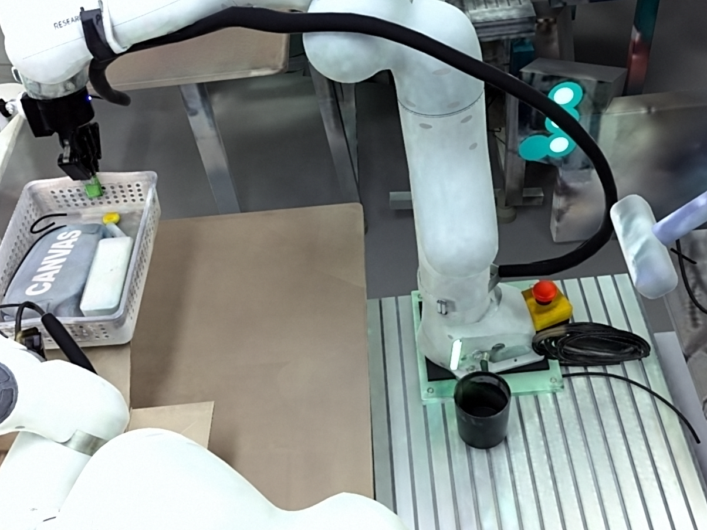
The camera is separated from point 57,429 by 79.8 cm.
The distance from the camera to point 107,260 exceeds that to point 75,372 by 30.1 cm.
In this image, the depth of the black cup at 474,399 is roughly 130.2 cm.
The camera is separated from point 601,506 by 119.2 cm.
Straight-line distance, point 487,244 to the black cup at 474,399: 34.3 cm.
